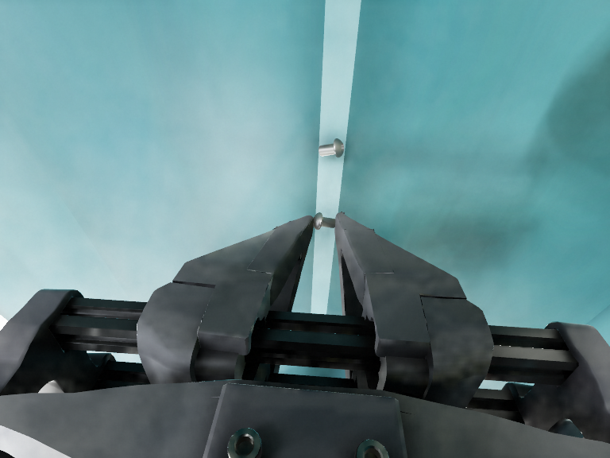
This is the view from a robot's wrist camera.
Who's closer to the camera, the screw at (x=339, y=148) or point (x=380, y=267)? Point (x=380, y=267)
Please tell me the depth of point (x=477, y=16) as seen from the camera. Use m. About 0.110m
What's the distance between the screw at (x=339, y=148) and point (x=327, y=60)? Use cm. About 3.4cm
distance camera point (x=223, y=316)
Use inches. About 3.0in
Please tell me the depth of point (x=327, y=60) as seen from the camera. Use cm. About 12.3cm
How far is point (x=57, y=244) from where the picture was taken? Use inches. About 8.5in
